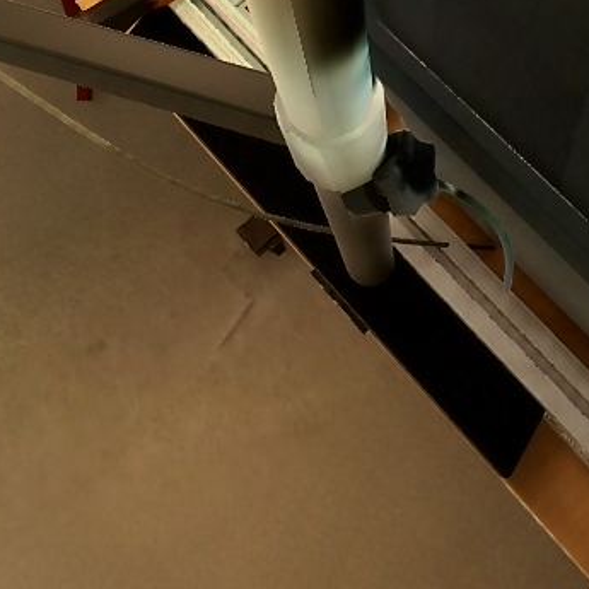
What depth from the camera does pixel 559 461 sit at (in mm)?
490

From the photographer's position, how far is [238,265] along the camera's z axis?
1.368 metres

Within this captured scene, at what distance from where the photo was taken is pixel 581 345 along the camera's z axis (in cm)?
50.0

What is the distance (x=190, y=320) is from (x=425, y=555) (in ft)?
1.903

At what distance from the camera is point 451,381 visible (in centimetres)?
47.5

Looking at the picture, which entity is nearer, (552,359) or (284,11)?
(284,11)

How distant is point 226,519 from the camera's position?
129.1 cm

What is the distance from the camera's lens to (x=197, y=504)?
1302 millimetres

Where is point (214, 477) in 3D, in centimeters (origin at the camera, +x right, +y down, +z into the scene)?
(-13.5, 31.2, 130.6)

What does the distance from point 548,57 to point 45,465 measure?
48.08 inches

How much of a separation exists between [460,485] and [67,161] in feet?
3.169

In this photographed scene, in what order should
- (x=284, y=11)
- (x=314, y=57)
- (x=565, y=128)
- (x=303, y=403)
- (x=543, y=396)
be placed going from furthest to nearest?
(x=303, y=403) → (x=543, y=396) → (x=565, y=128) → (x=314, y=57) → (x=284, y=11)

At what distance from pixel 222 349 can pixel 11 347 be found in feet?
1.289

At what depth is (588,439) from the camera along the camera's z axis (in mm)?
451

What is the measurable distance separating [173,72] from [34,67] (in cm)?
7.2

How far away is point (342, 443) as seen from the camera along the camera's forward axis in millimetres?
1288

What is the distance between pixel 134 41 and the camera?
0.284 m

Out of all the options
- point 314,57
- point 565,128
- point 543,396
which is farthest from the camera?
point 543,396

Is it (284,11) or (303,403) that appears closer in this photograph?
(284,11)

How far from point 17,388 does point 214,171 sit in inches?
20.91

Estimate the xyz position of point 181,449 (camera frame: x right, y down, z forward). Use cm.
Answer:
(-19.4, 26.7, 132.1)

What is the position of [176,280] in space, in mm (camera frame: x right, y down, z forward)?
(-219, -29, 1377)
